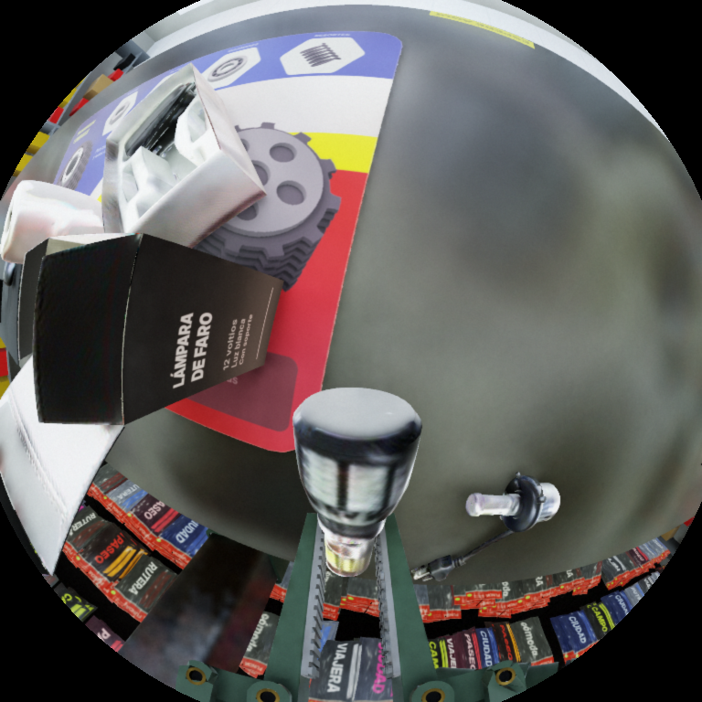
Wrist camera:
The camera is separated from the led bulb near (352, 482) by 59 millimeters.
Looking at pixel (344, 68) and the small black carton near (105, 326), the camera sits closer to the small black carton near (105, 326).
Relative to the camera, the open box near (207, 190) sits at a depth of 113 millimeters.
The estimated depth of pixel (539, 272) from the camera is 138 millimeters.
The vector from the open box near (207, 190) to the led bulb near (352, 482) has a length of 156 millimeters.
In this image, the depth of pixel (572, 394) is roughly 144 millimeters.
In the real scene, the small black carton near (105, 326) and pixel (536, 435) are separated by 232 millimeters, point to point.
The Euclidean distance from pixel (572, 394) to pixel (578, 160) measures 194 millimeters.
